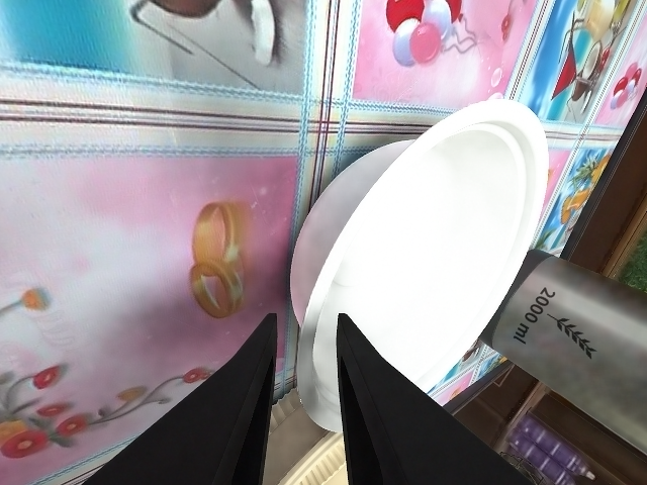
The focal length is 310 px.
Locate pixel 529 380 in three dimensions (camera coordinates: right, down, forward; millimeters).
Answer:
(745, 499, 1130)

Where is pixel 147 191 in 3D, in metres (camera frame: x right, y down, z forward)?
(-0.057, -0.017, 0.102)

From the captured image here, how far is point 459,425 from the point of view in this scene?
5.6 cm

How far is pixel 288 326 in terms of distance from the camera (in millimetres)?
169

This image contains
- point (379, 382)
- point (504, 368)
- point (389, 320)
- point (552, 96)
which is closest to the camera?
point (379, 382)

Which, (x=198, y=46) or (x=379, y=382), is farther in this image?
(x=198, y=46)

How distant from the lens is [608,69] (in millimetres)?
269

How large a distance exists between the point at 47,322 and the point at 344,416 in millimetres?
101

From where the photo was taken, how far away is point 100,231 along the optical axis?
0.325 ft

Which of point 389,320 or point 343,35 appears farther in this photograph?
point 389,320

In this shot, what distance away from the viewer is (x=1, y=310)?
0.093 m

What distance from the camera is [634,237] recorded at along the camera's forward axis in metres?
0.875

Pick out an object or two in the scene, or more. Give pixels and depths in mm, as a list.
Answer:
- white bowl (465, 238): 190 mm

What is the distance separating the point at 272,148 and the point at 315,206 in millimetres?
28

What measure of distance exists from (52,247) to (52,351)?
1.54 inches

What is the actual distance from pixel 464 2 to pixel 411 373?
190 millimetres

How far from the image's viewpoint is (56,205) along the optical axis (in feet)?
0.295

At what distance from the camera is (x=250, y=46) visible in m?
0.101
